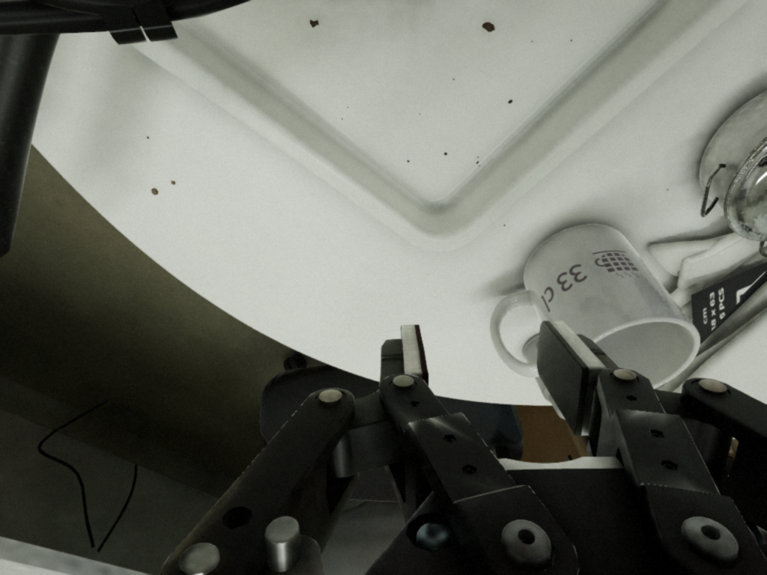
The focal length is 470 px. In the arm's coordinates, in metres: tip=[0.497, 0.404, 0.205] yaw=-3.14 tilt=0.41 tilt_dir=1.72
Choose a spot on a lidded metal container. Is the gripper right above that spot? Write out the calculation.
Lidded metal container: pixel (740, 134)
Spot straight below the gripper: (418, 145)
Error right in the picture ≈ 0.192 m
Error up in the picture ≈ 0.003 m
Picture right, in the arm's axes = (cos(yaw), sin(yaw)) = (cos(-3.14), sin(-3.14)) = (-1.000, -0.002)
Picture up, in the arm's axes = (-sin(yaw), cos(yaw)) = (0.002, -1.000)
Move = error right × picture right + error up × picture up = 0.192 × (-1.000, -0.002) + 0.003 × (0.002, -1.000) = (-0.192, -0.003) m
New position = tip + move = (0.497, 0.404) + (-0.192, -0.003) = (0.305, 0.401) m
Length of the move = √((-0.192)² + (-0.003)²) = 0.192 m
Lined up (within 0.02 m)? 0.192 ≥ 0.02, so no
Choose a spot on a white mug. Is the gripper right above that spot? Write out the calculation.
White mug: pixel (637, 336)
Spot straight below the gripper: (418, 145)
Error right in the picture ≈ 0.156 m
Error up in the picture ≈ -0.131 m
Picture right, in the arm's axes = (cos(yaw), sin(yaw)) = (cos(-3.14), sin(-3.14)) = (-1.000, -0.002)
Picture up, in the arm's axes = (-sin(yaw), cos(yaw)) = (0.002, -1.000)
Move = error right × picture right + error up × picture up = 0.156 × (-1.000, -0.002) + (-0.131) × (0.002, -1.000) = (-0.156, 0.131) m
New position = tip + move = (0.497, 0.404) + (-0.156, 0.131) = (0.341, 0.535) m
Length of the move = √((-0.156)² + 0.131²) = 0.204 m
Lined up (within 0.02 m)? 0.204 ≥ 0.02, so no
